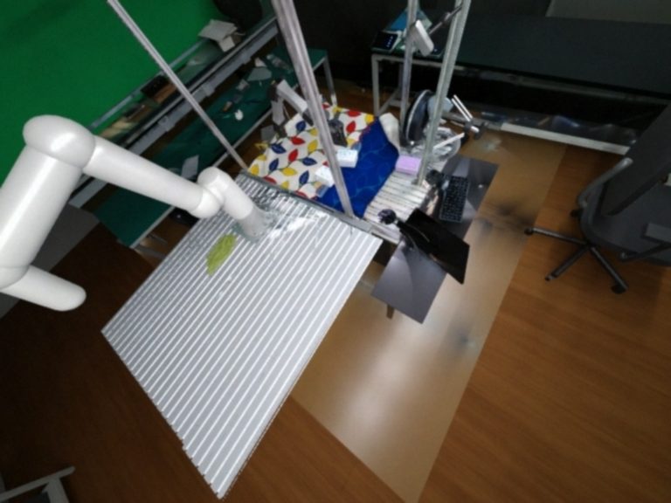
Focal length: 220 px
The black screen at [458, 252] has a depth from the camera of 100 centimeters.
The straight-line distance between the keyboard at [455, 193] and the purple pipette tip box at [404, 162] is 32 centimeters.
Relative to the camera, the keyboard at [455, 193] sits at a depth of 113 centimeters.
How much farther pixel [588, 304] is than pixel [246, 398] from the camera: 55 centimeters.
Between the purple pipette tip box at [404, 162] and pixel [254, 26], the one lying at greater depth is pixel [254, 26].
